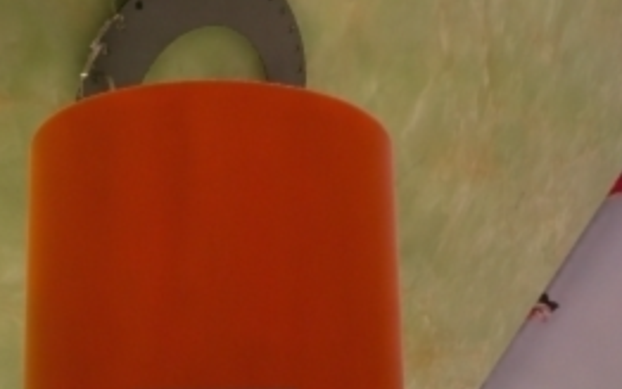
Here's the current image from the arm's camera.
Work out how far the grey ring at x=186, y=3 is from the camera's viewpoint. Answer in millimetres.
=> Around 299mm.
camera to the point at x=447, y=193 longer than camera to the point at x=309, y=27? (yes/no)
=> Yes.
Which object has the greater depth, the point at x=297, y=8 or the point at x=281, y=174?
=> The point at x=297, y=8.
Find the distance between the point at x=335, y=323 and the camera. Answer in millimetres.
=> Around 73mm.
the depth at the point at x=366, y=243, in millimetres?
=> Around 79mm.
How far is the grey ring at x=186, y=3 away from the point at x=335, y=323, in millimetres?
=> Around 251mm.
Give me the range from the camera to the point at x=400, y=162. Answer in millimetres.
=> Around 478mm.
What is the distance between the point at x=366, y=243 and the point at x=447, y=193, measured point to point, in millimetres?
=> Around 473mm.
